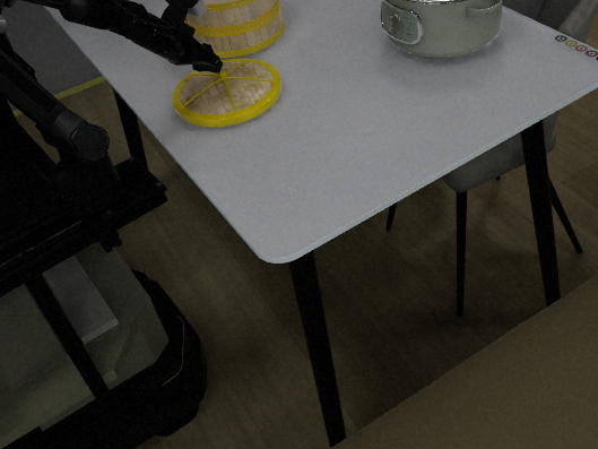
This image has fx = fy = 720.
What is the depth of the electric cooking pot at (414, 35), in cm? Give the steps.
True span ≈ 23.8 cm
Opposite edges: (381, 18), (501, 18)
Apparent span = 501 - 381 = 120 px
Depth = focal length * true span / apparent span = 720 * 23.8 / 120 = 142.8 cm
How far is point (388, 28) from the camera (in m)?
1.436
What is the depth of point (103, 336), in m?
1.551
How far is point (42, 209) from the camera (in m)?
1.277
